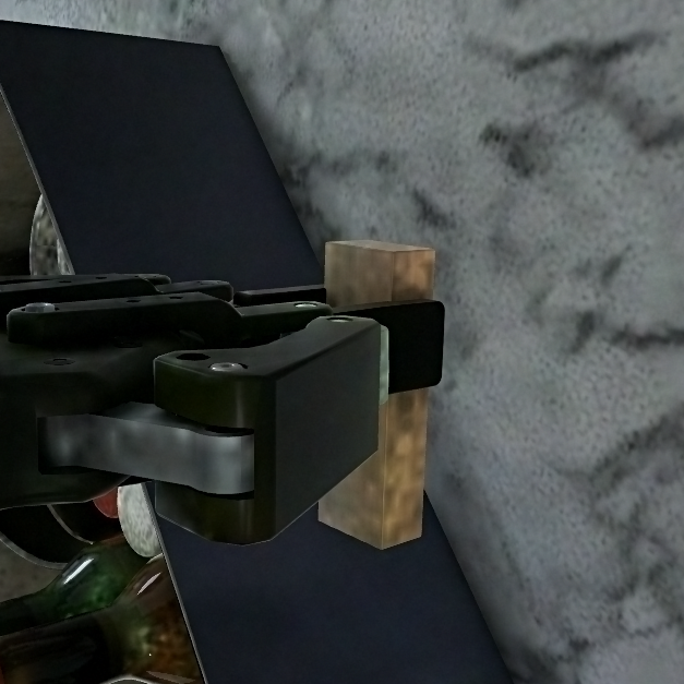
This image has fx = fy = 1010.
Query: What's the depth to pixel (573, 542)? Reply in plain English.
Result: Pixel (573, 542) sits 33.8 cm from the camera.
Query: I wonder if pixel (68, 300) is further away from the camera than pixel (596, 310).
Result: no
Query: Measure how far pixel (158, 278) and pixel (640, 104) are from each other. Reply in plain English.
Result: Between pixel (158, 278) and pixel (640, 104), the distance is 15.7 cm.
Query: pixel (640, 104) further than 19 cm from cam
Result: yes
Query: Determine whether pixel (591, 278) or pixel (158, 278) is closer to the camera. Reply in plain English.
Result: Weighing pixel (591, 278) against pixel (158, 278) for camera distance, the nearer is pixel (158, 278).
